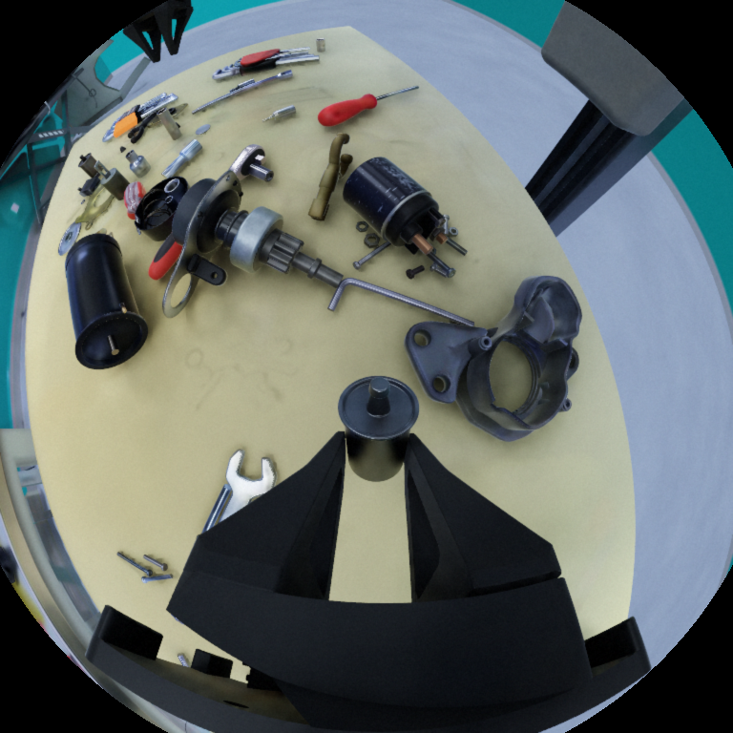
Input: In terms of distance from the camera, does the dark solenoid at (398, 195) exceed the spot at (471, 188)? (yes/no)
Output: No
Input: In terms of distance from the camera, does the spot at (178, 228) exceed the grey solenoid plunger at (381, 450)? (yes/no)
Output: Yes
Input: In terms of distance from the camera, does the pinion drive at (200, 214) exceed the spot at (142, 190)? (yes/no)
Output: No
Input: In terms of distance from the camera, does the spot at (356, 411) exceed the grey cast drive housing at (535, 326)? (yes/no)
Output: No
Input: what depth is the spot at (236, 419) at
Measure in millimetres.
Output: About 190 millimetres
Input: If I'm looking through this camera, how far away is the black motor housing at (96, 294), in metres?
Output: About 0.140 metres
